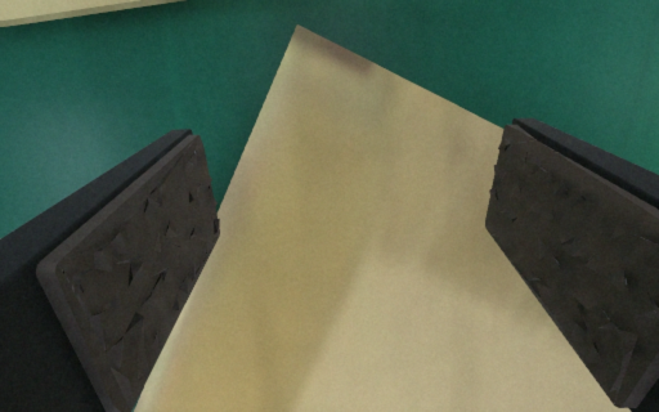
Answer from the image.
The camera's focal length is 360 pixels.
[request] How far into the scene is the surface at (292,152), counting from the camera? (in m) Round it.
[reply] Approx. 0.11 m.
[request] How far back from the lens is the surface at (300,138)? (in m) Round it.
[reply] Approx. 0.11 m.
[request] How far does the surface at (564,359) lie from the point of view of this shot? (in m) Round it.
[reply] Approx. 0.13 m.
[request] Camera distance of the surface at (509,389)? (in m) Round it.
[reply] Approx. 0.13 m.
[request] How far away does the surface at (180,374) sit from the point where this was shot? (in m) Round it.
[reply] Approx. 0.13 m.
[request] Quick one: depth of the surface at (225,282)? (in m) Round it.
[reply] Approx. 0.12 m.
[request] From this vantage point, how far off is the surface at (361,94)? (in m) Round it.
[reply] Approx. 0.11 m.
